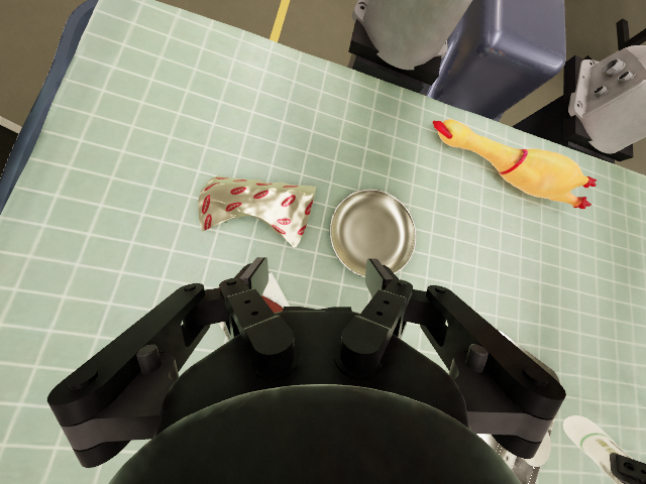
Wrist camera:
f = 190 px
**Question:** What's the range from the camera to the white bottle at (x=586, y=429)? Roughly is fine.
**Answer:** 23 centimeters

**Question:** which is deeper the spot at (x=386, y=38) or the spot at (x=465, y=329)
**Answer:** The spot at (x=386, y=38)

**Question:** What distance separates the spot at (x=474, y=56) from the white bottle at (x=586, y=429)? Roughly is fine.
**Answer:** 66 centimeters

